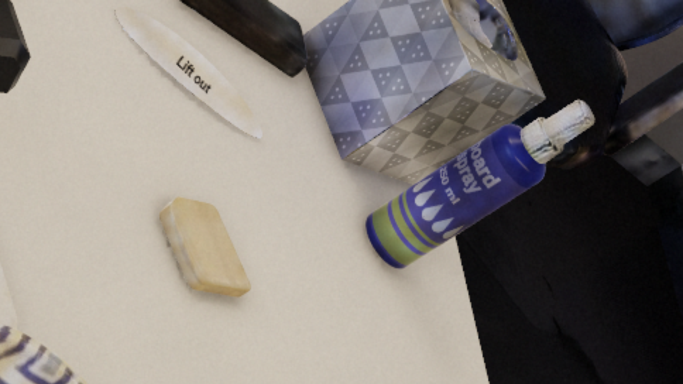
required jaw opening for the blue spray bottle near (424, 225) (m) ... 0.05
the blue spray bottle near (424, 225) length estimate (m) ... 0.19
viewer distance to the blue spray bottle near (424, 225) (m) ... 1.69
